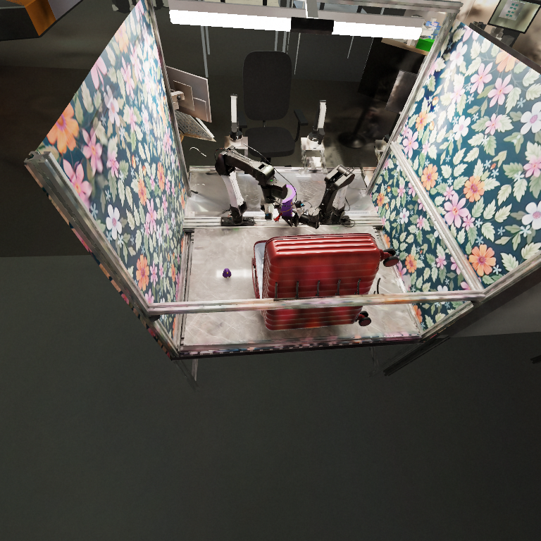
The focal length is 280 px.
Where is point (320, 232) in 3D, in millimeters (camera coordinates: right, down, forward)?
(302, -229, 1680)

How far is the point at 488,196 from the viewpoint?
3.365ft

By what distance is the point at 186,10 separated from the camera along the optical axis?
3.444 ft

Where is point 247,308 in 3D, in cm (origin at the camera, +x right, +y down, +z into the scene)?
(-7.6, 12.5, 91.7)

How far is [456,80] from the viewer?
1.158 m

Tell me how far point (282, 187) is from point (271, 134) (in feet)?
6.156

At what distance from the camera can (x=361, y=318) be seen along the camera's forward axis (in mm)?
1181

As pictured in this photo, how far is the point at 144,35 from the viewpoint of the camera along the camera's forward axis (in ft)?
3.247

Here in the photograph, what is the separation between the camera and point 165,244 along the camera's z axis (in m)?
1.249

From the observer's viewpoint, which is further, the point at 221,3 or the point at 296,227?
the point at 296,227

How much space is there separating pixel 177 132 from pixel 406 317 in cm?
149.7

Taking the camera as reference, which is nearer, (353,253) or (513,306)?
(353,253)

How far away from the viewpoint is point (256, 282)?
1394 mm

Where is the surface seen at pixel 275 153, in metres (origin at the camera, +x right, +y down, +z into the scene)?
(0.051, -1.132, 2.665)

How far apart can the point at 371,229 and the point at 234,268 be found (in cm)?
89.5

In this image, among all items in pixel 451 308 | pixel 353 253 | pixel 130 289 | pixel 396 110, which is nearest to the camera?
pixel 130 289

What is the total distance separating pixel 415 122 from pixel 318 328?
116.1 cm

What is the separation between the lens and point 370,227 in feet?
5.698

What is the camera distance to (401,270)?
62.49 inches

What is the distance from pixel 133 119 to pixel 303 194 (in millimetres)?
1179

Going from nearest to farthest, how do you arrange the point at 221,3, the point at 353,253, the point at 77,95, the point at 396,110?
the point at 77,95, the point at 353,253, the point at 221,3, the point at 396,110

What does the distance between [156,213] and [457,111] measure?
51.98 inches

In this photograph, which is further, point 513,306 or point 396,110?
point 396,110
